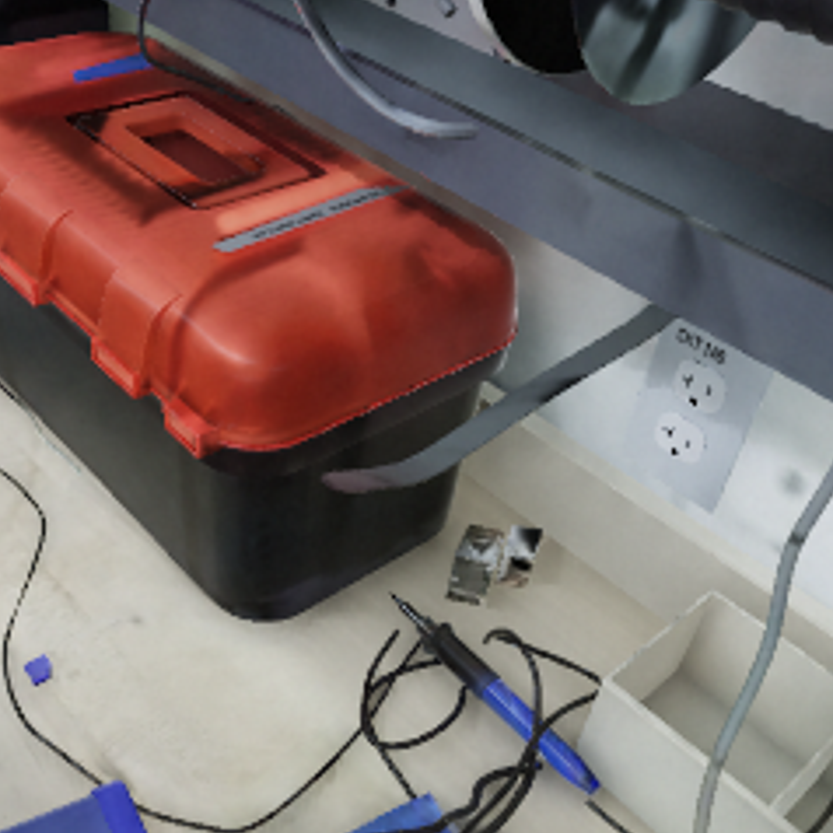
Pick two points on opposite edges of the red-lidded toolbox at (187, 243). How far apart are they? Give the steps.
True span ≈ 46.1 cm
Endpoints: (0, 46), (447, 517)
Span in pixels = √((447 - 0)² + (517 - 46)²) = 649 px
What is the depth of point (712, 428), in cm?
61.6
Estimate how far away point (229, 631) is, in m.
0.65
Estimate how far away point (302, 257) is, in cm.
57.0
